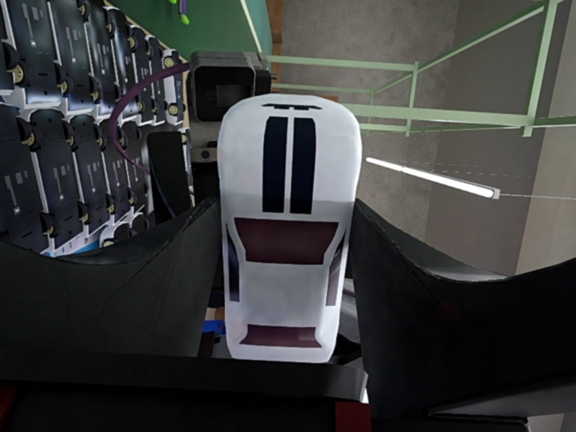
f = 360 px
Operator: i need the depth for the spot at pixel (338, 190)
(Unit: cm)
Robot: The spot at pixel (338, 190) sits about 13.5 cm away.
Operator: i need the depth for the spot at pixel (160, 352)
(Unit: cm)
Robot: The spot at pixel (160, 352) sits about 9.0 cm away.
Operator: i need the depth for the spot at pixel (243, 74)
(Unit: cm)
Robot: The spot at pixel (243, 74) sits about 24.0 cm away.
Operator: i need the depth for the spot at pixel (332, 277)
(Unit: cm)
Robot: The spot at pixel (332, 277) sits about 14.4 cm away.
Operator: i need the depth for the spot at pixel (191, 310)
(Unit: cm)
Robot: The spot at pixel (191, 310) sits about 11.4 cm away.
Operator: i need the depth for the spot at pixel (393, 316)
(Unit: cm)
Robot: The spot at pixel (393, 316) sits about 9.1 cm away.
